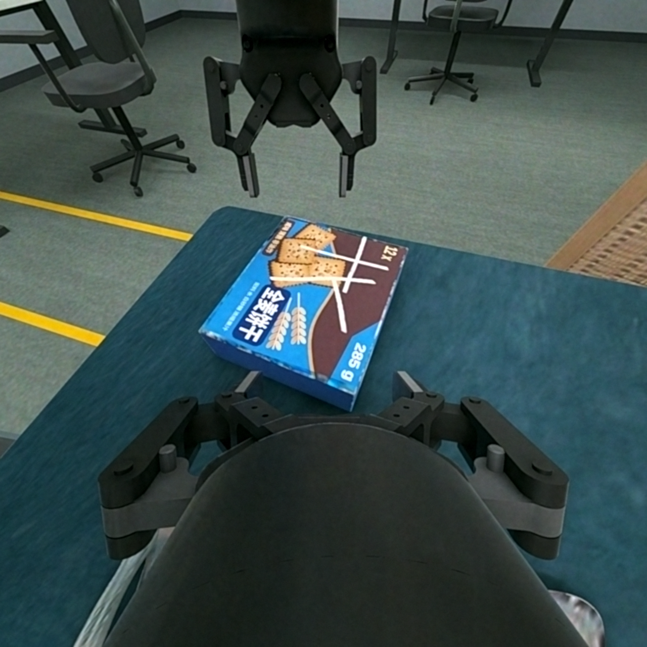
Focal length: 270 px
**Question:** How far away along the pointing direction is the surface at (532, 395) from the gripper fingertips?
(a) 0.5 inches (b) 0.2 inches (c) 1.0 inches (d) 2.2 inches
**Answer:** d

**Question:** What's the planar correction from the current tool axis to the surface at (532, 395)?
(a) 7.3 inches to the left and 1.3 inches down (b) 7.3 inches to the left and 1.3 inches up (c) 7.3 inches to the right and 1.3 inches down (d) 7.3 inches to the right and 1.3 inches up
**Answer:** c

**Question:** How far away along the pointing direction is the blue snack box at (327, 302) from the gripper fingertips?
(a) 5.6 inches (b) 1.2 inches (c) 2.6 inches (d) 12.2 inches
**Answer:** c

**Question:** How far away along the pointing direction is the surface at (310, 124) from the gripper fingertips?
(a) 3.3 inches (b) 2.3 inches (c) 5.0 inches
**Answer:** a

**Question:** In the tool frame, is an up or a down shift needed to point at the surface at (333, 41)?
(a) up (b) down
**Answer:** a

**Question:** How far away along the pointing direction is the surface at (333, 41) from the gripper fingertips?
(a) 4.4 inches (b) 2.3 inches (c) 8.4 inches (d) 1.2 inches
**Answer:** b

